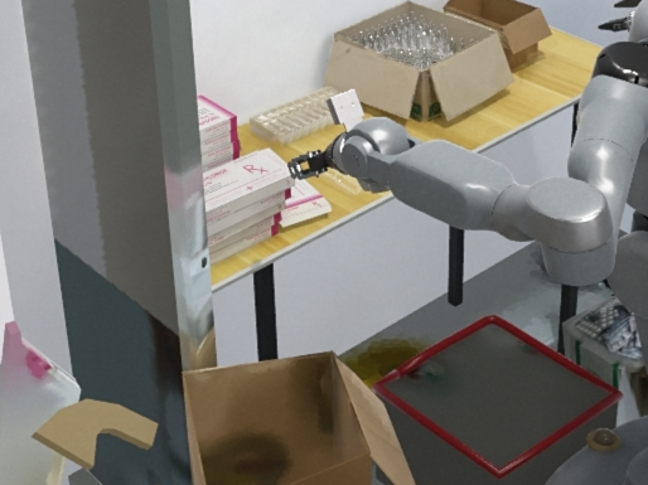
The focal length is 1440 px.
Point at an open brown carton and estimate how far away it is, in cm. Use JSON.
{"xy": [240, 427], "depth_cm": 234.2}
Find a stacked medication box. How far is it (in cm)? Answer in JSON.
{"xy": [237, 227], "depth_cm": 243.8}
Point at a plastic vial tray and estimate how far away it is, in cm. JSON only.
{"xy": [289, 124], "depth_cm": 281.8}
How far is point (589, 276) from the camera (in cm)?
179.7
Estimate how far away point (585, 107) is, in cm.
201.6
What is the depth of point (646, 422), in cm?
275.0
